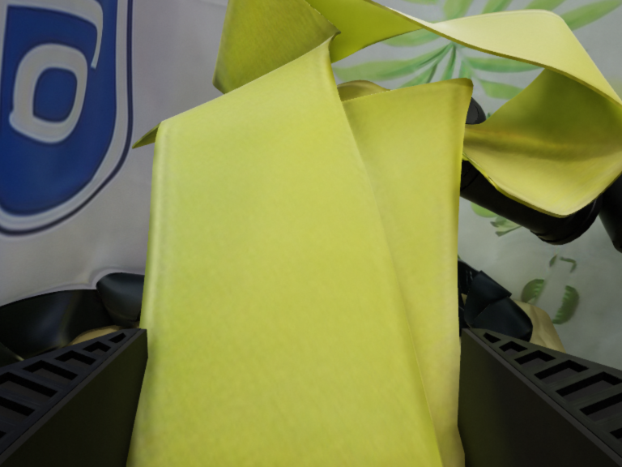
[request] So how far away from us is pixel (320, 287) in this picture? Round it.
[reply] It's about 8 centimeters away.
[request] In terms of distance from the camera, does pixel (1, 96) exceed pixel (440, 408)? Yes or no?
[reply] Yes.
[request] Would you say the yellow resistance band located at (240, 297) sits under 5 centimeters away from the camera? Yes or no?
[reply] No.
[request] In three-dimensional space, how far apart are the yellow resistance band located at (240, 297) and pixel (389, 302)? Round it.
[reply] Around 3 centimeters.
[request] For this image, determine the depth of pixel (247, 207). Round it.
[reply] I'd estimate 10 centimeters.
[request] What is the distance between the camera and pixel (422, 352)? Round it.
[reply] Approximately 9 centimeters.
